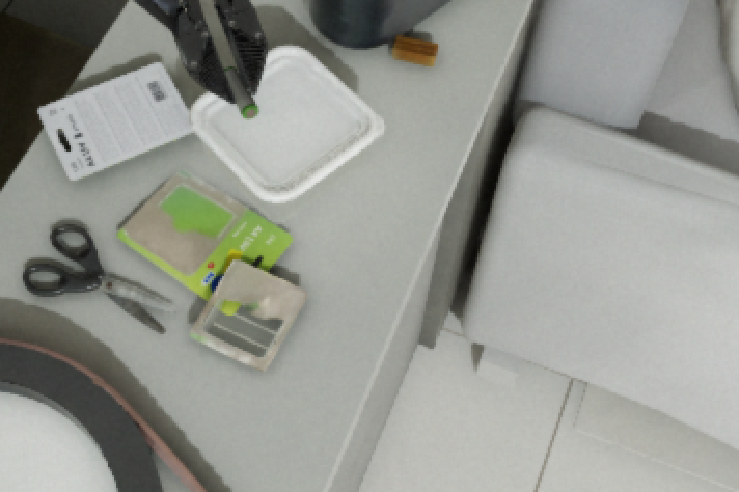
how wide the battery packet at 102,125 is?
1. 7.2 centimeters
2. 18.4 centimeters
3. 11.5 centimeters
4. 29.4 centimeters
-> 3. 11.5 centimeters
